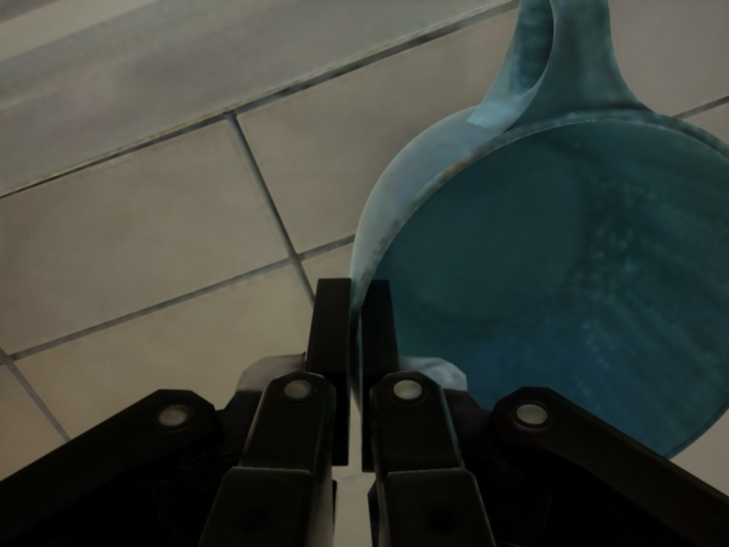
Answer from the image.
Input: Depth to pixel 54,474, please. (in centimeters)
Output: Approx. 8.8 centimeters
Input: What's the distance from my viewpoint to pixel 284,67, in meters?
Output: Approx. 0.207 meters
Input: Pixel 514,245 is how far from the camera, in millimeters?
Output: Approx. 200 millimeters
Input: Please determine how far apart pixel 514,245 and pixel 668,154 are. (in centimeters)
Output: Approx. 5.6 centimeters
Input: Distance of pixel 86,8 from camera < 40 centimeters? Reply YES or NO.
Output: YES
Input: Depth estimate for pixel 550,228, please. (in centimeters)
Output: Approx. 19.9 centimeters
